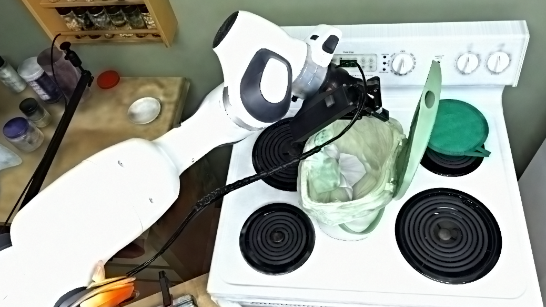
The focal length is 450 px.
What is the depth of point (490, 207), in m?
1.10
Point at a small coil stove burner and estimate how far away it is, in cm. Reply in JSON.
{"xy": [471, 160], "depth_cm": 116.2}
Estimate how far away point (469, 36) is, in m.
1.08
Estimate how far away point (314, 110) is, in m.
0.72
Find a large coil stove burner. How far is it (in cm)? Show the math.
Pixel: (445, 233)
Opposite edges: (406, 240), (484, 226)
Apparent span = √((484 − 406)² + (240 − 226)²) = 79 px
Actual span ≈ 18.9 cm
Depth = focal length × actual span ÷ apparent span = 450 × 18.9 ÷ 79 = 107.7 cm
